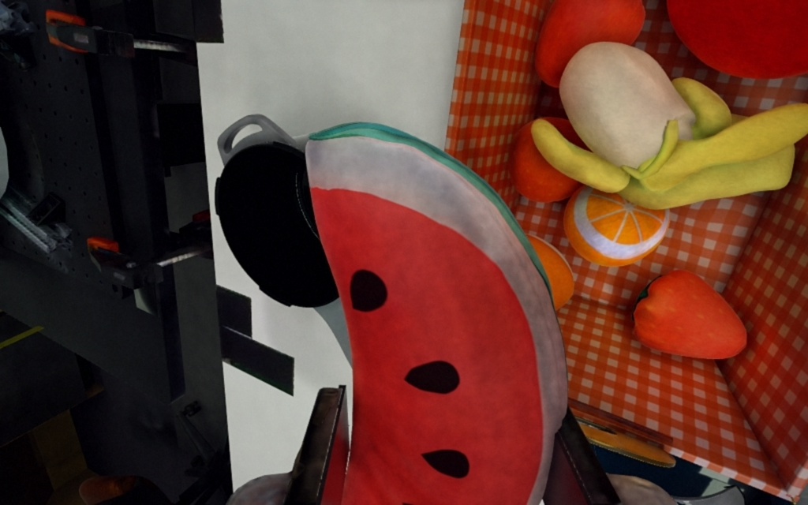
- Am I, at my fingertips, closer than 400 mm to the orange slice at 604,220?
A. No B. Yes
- B
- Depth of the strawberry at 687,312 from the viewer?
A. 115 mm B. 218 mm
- B
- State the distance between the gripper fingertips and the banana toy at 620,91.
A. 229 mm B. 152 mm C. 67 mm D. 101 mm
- B
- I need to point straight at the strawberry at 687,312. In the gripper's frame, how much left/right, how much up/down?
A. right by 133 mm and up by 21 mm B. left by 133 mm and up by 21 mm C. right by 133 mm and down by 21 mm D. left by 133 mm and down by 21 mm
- C
